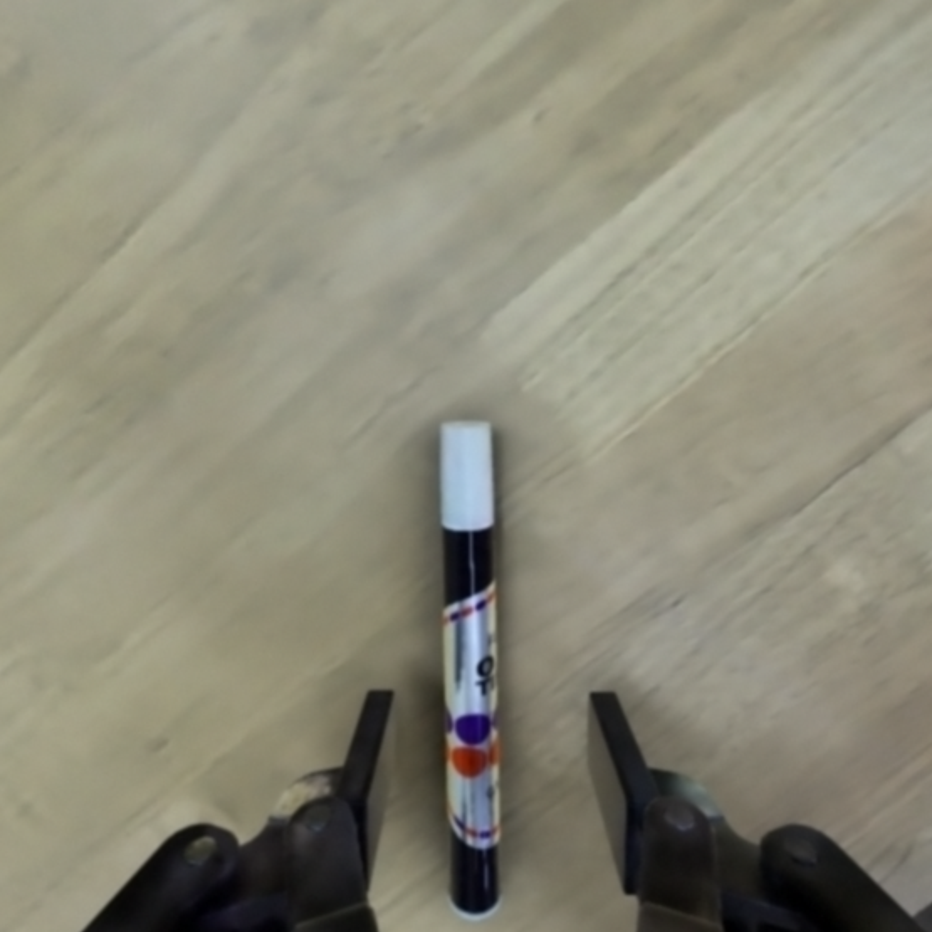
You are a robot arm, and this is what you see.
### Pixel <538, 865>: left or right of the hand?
right

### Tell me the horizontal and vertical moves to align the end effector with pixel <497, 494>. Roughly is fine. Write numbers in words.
zero inches right / two inches up

